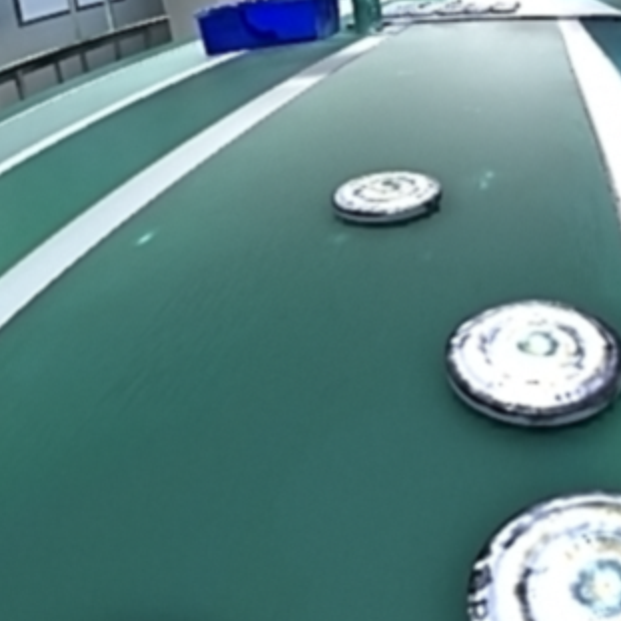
### Is the point at column 408, row 578 less than 0.21 metres from the camera? Answer yes or no.
yes

### Tell me the distance from the camera to the blue parts bin at column 272, row 10. Use m. Round it.
0.79 metres

### Distance of the gray board at column 564, row 14 from camera < 0.3 metres? Answer yes or no.
no

### Give the depth of the point at column 492, row 540 relative to the camera. Use m. Round it.
0.10 metres

